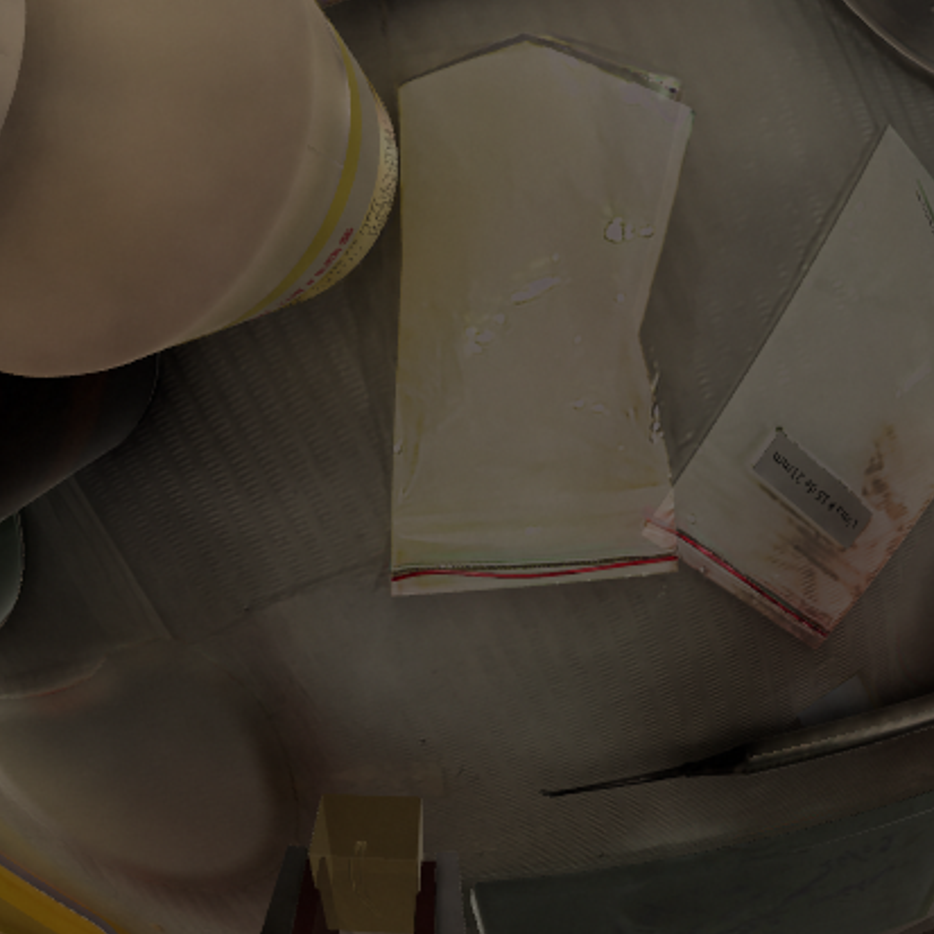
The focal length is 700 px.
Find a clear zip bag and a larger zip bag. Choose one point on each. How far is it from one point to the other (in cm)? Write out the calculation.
Clear zip bag: pixel (799, 487), depth ≈ 11.7 cm
Larger zip bag: pixel (539, 331), depth ≈ 10.7 cm
Offset across the image ≈ 5.6 cm
Depth offset = 11.7 - 10.7 = 1.0 cm
Total distance = √(offset across the image² + depth offset²) = √(5.6² + 1.0²) = 5.7 cm
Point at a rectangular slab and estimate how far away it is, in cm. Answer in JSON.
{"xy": [718, 907], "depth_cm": 15.0}
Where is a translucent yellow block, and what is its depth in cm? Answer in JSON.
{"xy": [372, 853], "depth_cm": 9.2}
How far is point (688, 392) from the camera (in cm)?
11.5
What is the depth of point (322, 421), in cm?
11.9
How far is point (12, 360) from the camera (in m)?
0.05
